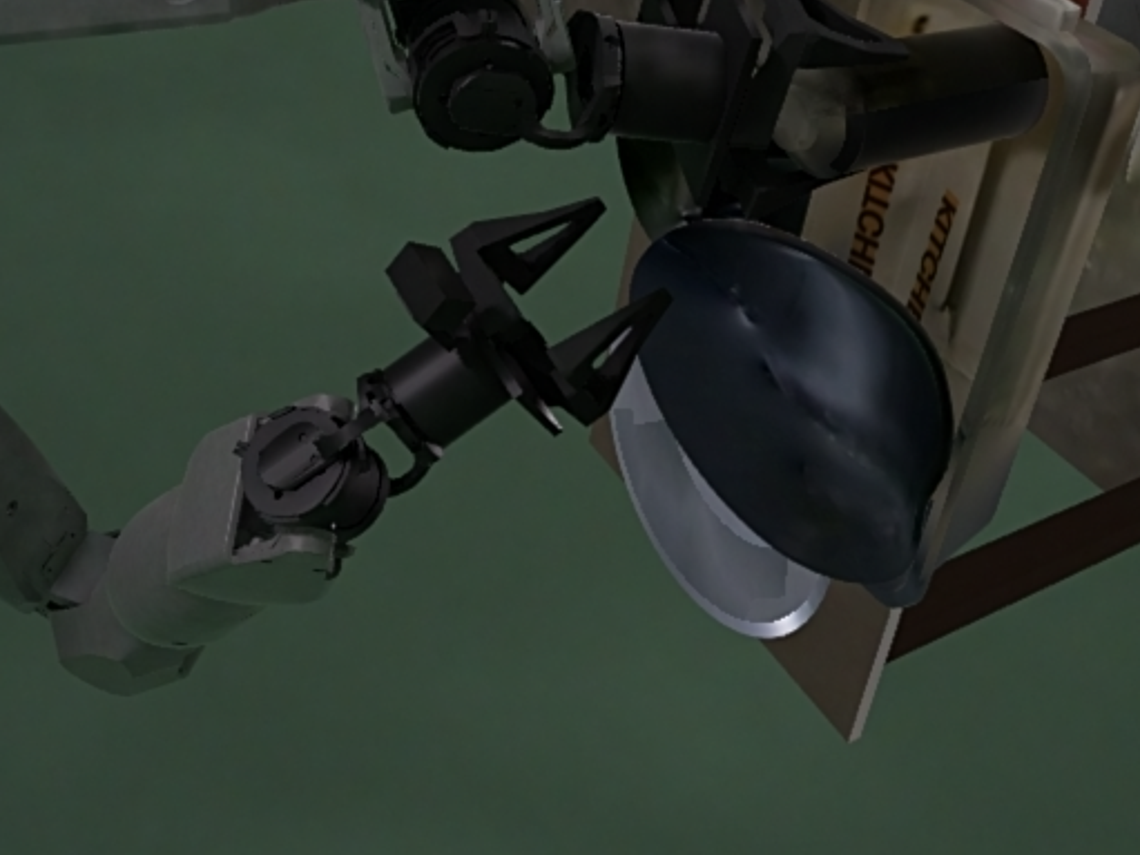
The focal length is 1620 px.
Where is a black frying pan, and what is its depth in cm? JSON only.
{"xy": [831, 362], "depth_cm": 100.8}
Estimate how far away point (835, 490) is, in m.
1.031
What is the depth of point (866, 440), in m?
1.011
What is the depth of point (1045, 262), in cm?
89.5
